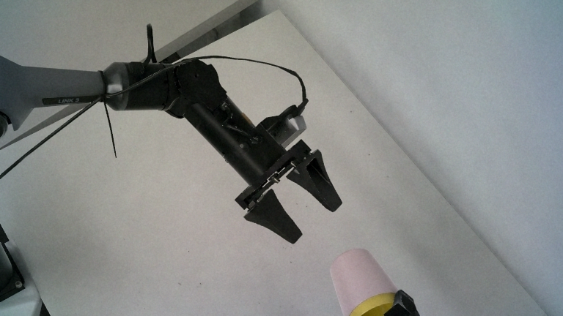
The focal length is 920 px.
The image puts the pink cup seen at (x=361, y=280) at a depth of 1.07 m.
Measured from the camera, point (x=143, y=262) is 1.36 m away.
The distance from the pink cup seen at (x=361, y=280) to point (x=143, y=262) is 0.42 m.
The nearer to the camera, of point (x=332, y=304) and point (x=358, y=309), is point (x=358, y=309).
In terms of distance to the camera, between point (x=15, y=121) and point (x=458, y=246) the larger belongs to point (x=458, y=246).
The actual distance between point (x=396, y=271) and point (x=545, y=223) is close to 0.25 m.
